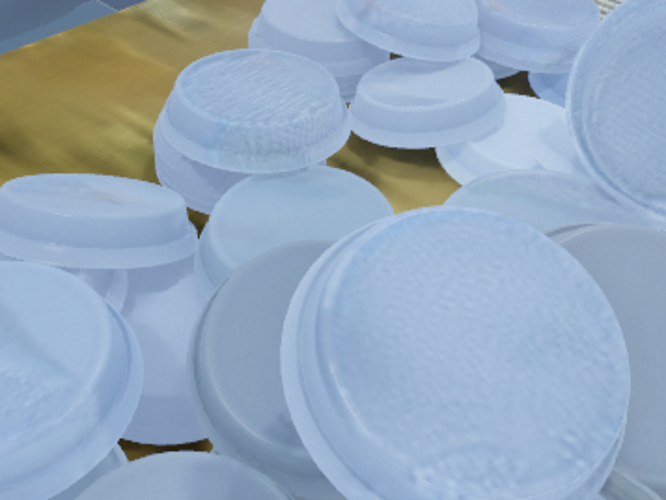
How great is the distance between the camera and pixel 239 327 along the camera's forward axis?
0.207 metres

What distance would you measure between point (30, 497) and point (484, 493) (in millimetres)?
110

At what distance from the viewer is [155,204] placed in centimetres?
26.2

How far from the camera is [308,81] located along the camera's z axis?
299 millimetres

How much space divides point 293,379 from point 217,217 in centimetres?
11.4

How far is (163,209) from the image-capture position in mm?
252

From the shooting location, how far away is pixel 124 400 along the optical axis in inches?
7.41

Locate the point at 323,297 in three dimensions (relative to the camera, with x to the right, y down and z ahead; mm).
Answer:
(-2, 11, 156)

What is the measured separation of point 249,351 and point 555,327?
8.8 centimetres

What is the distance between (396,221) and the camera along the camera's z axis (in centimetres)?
16.7

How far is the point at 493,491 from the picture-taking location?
0.140 m

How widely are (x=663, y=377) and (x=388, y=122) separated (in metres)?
0.198

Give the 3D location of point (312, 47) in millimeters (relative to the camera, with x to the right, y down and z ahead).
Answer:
(-11, -110, 371)

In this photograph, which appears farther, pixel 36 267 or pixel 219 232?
pixel 219 232

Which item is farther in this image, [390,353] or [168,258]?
[168,258]

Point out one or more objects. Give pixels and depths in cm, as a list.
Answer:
- white lid [133, 226]: 23.9 cm

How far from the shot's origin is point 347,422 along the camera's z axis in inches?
5.66

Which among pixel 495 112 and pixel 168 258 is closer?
pixel 168 258
